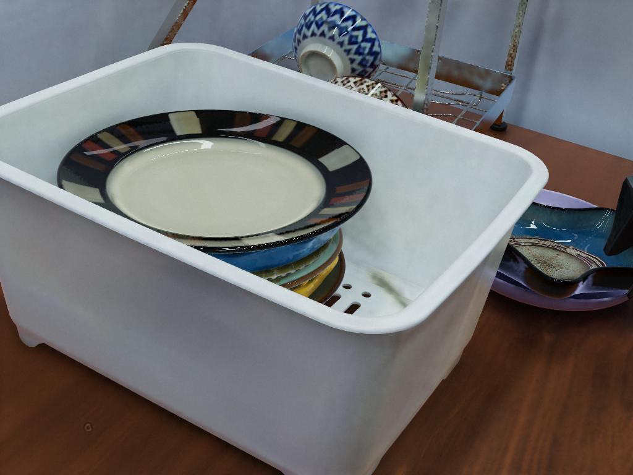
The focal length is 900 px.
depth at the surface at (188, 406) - 590 millimeters.
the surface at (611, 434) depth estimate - 663 millimeters.
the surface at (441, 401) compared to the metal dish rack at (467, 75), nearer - The surface at (441, 401).
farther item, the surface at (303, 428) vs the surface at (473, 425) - The surface at (473, 425).
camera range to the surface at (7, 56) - 734 millimeters.
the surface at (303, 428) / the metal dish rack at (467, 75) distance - 663 millimeters.
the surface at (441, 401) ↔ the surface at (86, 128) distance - 344 millimeters.
